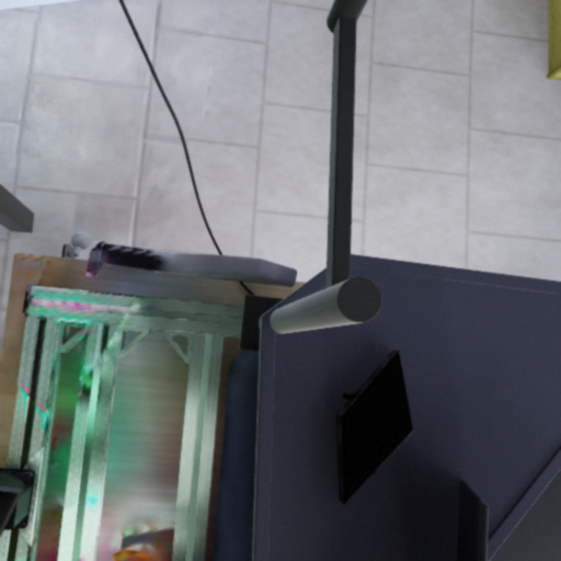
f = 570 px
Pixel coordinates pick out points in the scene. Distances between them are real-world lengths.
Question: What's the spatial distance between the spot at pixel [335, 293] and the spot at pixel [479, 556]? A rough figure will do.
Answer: 35cm

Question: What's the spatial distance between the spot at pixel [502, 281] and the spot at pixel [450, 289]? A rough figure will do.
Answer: 7cm

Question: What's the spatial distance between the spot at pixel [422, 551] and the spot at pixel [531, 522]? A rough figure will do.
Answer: 25cm

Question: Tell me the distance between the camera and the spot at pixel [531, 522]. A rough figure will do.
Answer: 79cm

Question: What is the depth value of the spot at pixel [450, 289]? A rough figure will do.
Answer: 68cm

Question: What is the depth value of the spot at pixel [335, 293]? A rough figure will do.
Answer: 36cm

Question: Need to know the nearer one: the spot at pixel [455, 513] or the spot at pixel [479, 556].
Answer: The spot at pixel [479, 556]

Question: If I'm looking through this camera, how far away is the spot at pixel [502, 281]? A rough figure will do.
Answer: 69cm

